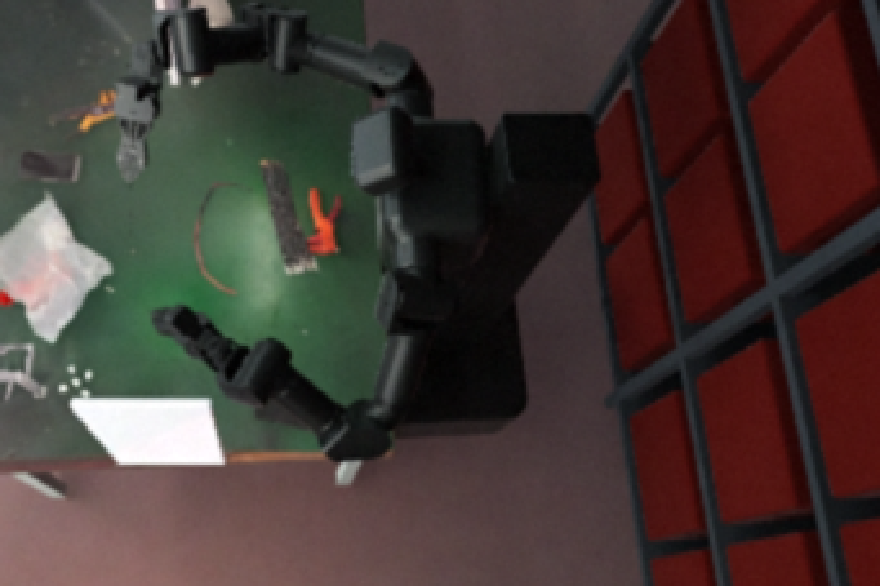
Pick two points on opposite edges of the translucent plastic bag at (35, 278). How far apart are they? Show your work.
Real size ≈ 21.1 cm
Opposite edges: (6, 304), (76, 243)
Size in the image = √((76 − 6)² + (304 − 243)²) = 93 px
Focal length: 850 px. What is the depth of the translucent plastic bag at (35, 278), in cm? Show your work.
Depth = focal length × real size ÷ size in the image = 850 × 21.1 ÷ 93 = 192.8 cm
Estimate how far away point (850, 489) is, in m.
1.71
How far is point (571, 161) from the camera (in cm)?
159.7
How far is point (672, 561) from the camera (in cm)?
247.4
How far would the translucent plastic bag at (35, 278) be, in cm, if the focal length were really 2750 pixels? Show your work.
Depth = focal length × real size ÷ size in the image = 2750 × 21.1 ÷ 93 = 623.9 cm
